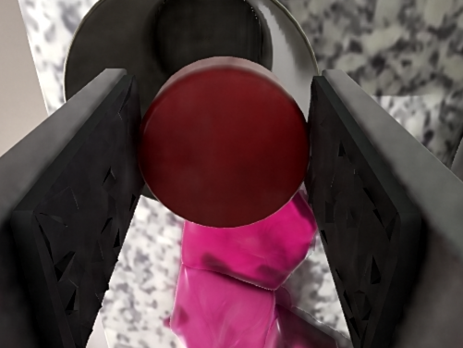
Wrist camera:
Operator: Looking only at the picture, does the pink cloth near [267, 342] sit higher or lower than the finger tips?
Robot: lower
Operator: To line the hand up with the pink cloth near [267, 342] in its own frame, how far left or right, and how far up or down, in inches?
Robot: 1.2 in to the right; 10.0 in down
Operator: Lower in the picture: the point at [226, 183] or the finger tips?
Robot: the point at [226, 183]
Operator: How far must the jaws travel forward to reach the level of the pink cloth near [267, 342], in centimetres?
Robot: 12.5 cm
